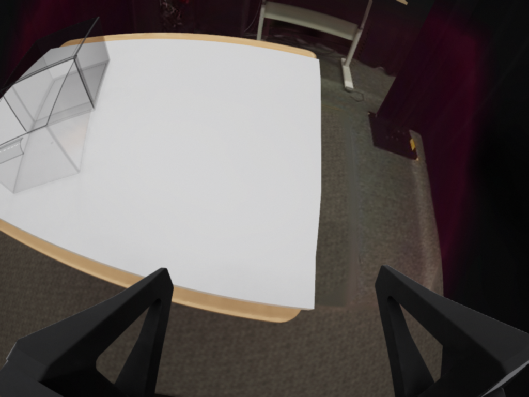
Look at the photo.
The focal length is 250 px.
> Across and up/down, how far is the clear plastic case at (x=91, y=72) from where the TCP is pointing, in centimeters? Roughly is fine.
30 centimetres left, 13 centimetres up
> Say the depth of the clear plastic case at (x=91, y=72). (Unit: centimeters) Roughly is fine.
31 centimetres
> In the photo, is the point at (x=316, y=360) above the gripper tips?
no
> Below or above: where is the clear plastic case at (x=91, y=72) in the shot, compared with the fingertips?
above
